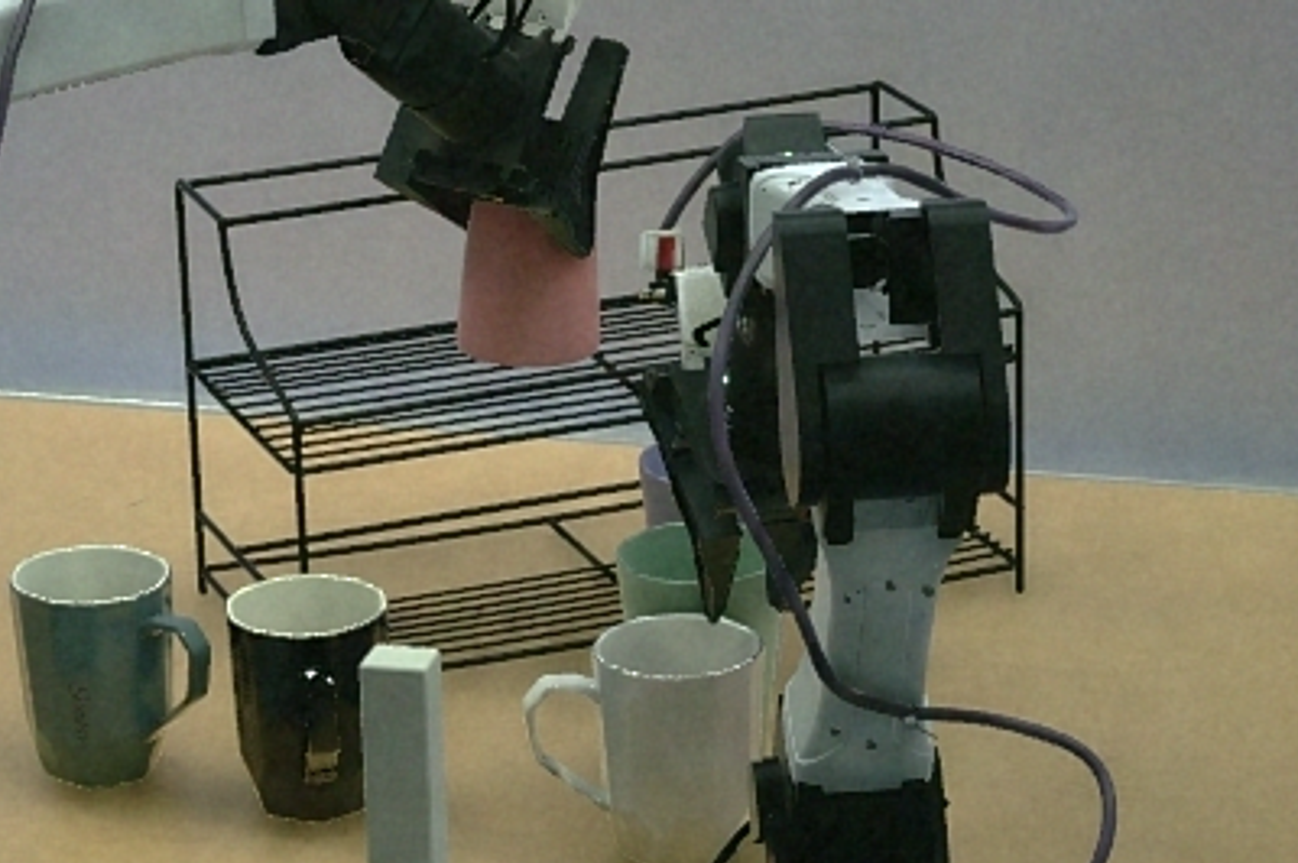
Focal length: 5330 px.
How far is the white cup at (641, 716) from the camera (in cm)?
270.8
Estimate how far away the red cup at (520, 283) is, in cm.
286.1
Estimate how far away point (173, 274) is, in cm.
335.6
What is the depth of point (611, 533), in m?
3.115
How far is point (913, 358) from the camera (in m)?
2.246
